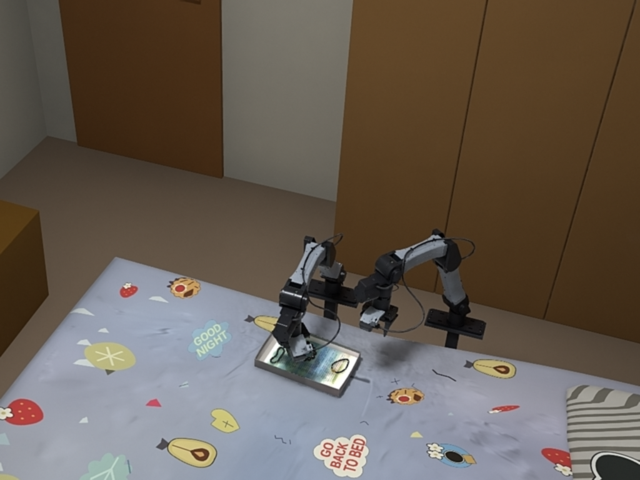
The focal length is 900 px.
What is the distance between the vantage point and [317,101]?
4314 millimetres

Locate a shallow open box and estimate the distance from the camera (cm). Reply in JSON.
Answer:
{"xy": [265, 350], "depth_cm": 299.4}

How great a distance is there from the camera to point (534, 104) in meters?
3.416

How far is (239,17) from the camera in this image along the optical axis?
4.176 m

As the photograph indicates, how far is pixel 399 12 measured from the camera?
3.363 m

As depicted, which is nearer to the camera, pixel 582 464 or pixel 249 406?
pixel 582 464

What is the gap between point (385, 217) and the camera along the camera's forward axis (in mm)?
3945

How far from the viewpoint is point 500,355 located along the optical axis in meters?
3.826

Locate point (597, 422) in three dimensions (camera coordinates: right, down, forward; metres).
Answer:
(0.834, 0.550, 2.700)

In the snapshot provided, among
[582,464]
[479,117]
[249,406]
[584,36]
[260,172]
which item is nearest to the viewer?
[582,464]

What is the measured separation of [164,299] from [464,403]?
3.602ft

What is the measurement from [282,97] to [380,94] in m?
0.889

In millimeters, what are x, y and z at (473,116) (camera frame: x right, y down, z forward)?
(603, -485, 3525)

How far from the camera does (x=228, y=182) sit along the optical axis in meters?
4.714

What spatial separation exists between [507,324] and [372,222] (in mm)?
749

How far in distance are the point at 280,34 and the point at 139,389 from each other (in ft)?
6.534

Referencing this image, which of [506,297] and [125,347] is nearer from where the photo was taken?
[125,347]

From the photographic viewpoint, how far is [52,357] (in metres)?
2.895
